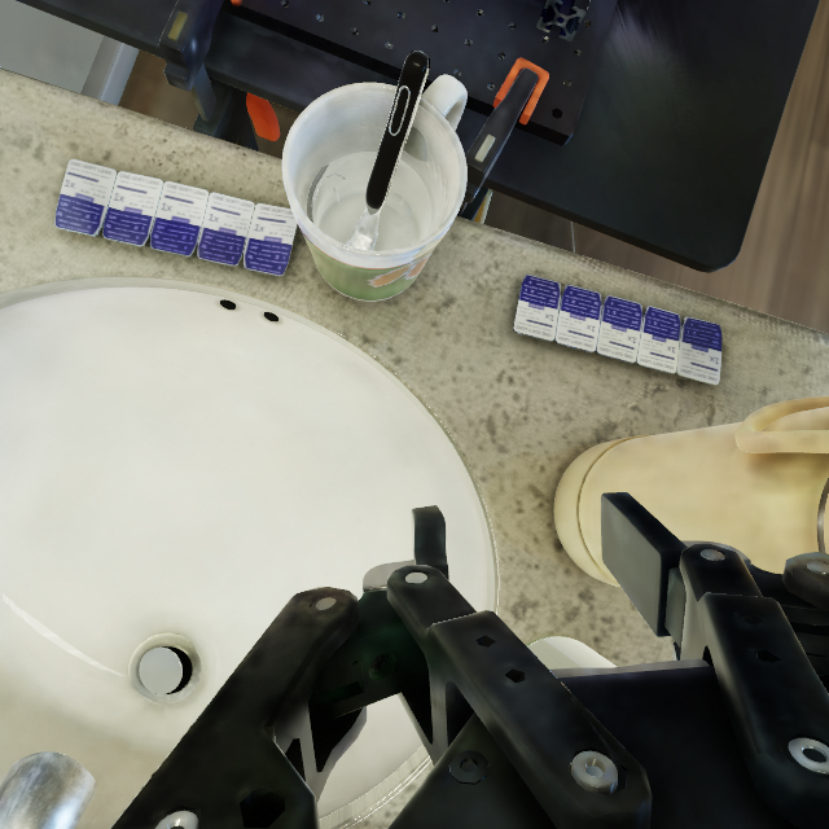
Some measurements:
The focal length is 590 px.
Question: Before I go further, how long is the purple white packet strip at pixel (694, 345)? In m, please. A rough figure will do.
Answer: 0.15 m.

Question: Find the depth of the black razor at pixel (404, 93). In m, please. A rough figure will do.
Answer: Depth: 0.29 m.

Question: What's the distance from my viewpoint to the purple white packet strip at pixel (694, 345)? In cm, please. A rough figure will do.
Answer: About 41 cm.

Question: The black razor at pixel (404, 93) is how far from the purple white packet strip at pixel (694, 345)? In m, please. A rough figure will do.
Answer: I'd say 0.26 m.

